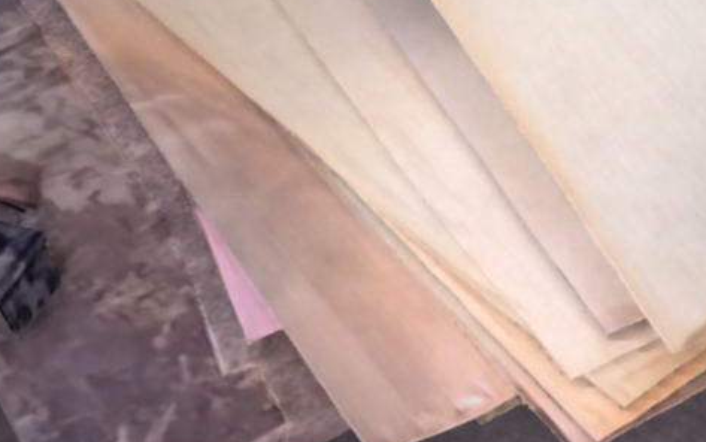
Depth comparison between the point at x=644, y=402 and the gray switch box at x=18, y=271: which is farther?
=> The gray switch box at x=18, y=271
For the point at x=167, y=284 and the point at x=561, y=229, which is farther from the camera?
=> The point at x=167, y=284
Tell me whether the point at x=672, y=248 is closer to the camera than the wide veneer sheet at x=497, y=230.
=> Yes
